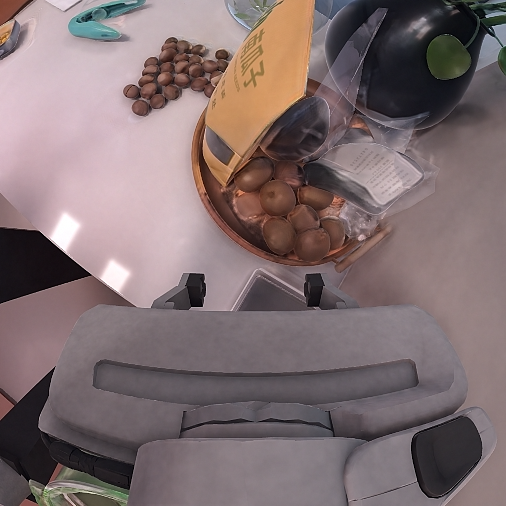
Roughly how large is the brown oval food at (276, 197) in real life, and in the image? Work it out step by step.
Physical span ≈ 4.6 cm
Edge pixels: (268, 181), (285, 215)
Span in the image = √((285 − 268)² + (215 − 181)²) = 38 px
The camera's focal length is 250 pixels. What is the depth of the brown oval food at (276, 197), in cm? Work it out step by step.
Distance = focal length × physical span / span in the image = 250 × 4.6 / 38 = 30.3 cm
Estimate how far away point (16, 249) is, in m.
0.342
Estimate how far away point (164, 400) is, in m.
0.082
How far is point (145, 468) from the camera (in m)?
0.047
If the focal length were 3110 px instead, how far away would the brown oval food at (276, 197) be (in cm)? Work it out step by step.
Distance = focal length × physical span / span in the image = 3110 × 4.6 / 38 = 376.5 cm
